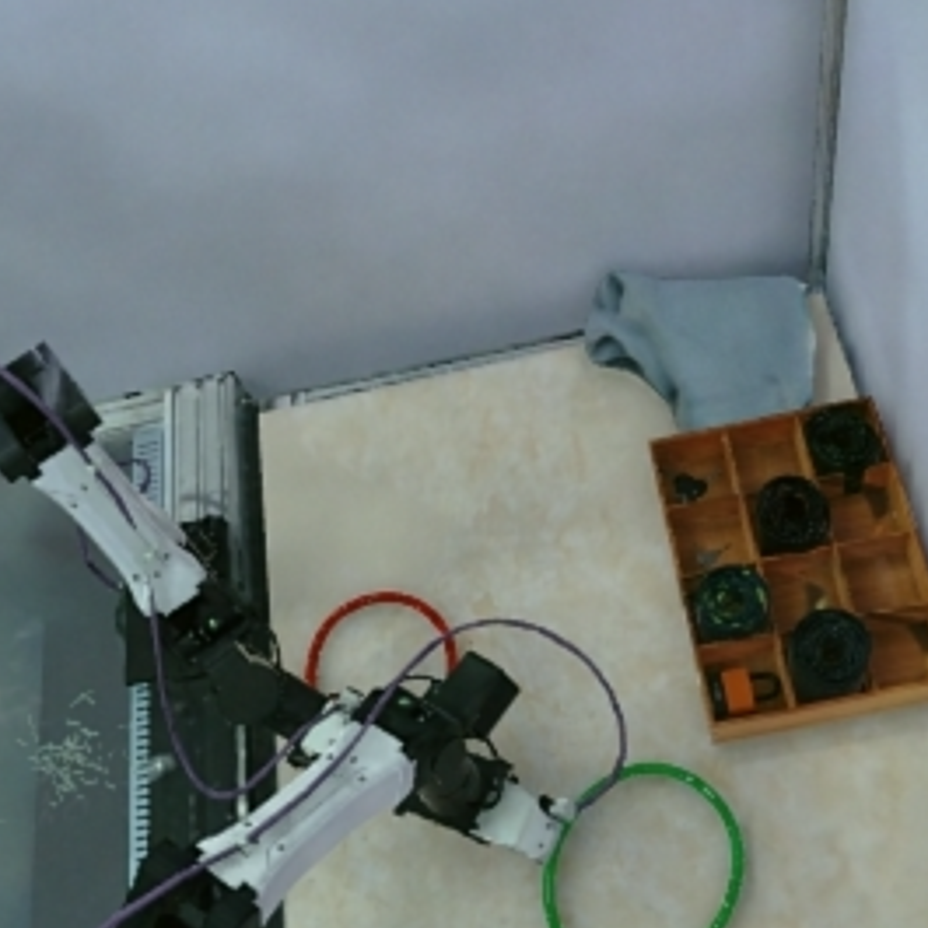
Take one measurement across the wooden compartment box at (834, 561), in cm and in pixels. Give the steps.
Physical span ≈ 26.3 cm
Edges: (680, 595), (920, 543)
Apparent span = √((920 − 680)² + (595 − 543)²) = 246 px
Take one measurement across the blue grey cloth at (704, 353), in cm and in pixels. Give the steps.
Physical span ≈ 27.2 cm
Edges: (585, 349), (811, 358)
Apparent span = √((811 − 585)² + (358 − 349)²) = 226 px
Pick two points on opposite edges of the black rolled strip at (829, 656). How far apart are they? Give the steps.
Physical span ≈ 9.3 cm
Edges: (829, 609), (829, 699)
Apparent span = 699 − 609 = 90 px
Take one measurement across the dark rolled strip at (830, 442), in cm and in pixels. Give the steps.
Physical span ≈ 8.6 cm
Edges: (803, 427), (871, 465)
Apparent span = √((871 − 803)² + (465 − 427)²) = 78 px
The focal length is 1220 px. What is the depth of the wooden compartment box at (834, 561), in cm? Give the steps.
Depth = focal length × physical span ÷ apparent span = 1220 × 26.3 ÷ 246 = 130.4 cm
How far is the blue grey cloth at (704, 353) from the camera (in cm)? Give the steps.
Depth = focal length × physical span ÷ apparent span = 1220 × 27.2 ÷ 226 = 146.8 cm
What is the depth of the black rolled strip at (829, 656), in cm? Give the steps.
Depth = focal length × physical span ÷ apparent span = 1220 × 9.3 ÷ 90 = 126.1 cm
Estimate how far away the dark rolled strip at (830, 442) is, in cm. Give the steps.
Depth = focal length × physical span ÷ apparent span = 1220 × 8.6 ÷ 78 = 134.5 cm
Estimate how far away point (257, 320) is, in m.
1.49
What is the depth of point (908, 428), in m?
1.31
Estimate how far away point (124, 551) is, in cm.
108.9
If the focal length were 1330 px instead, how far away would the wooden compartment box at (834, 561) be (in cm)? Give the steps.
Depth = focal length × physical span ÷ apparent span = 1330 × 26.3 ÷ 246 = 142.2 cm
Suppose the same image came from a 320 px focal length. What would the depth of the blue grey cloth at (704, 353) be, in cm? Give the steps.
Depth = focal length × physical span ÷ apparent span = 320 × 27.2 ÷ 226 = 38.5 cm
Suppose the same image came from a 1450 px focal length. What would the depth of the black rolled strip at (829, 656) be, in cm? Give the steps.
Depth = focal length × physical span ÷ apparent span = 1450 × 9.3 ÷ 90 = 149.8 cm
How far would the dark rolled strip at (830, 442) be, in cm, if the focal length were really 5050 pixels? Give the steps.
Depth = focal length × physical span ÷ apparent span = 5050 × 8.6 ÷ 78 = 556.8 cm
